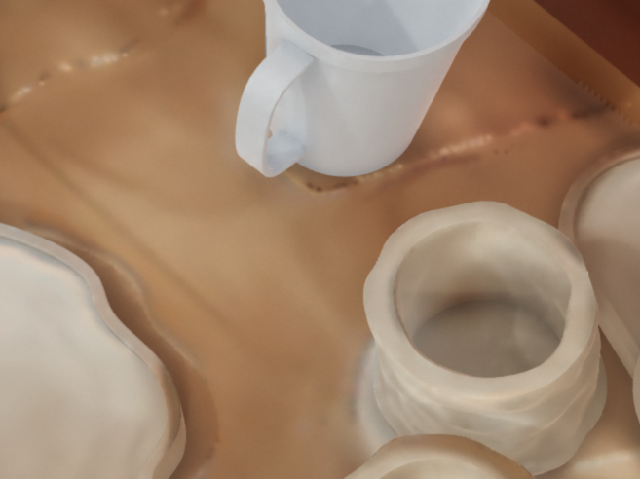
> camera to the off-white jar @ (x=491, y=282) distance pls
43.1 inches
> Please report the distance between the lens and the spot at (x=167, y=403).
42.3 inches
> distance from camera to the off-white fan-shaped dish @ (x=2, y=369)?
42.8 inches
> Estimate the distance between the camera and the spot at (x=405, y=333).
40.6 inches
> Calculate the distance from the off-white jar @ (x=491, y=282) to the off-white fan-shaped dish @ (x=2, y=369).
7.0 inches
